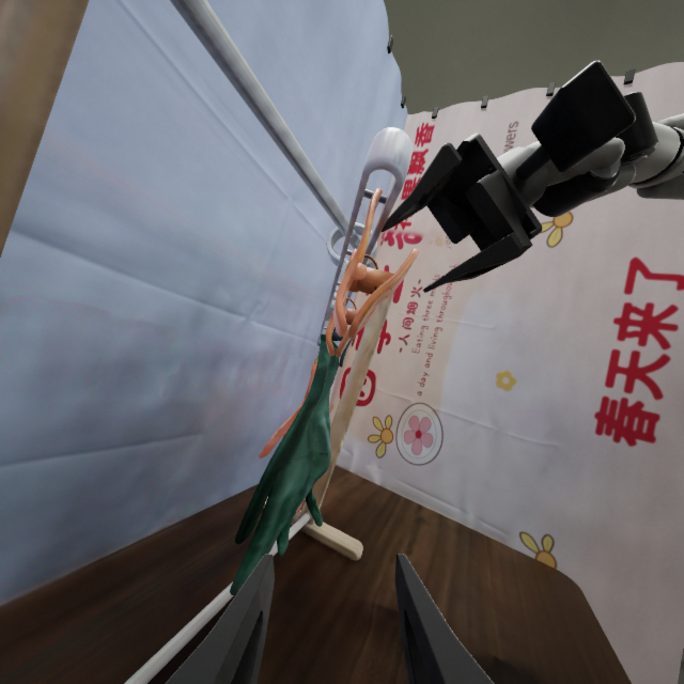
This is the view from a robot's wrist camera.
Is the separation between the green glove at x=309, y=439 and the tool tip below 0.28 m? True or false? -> true
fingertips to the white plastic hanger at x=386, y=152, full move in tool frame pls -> right by 0.019 m, up by 0.154 m, forward by 0.030 m
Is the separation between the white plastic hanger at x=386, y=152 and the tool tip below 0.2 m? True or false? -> true
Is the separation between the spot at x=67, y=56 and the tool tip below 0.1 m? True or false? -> false
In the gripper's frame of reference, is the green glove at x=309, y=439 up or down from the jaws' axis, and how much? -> down by 0.025 m
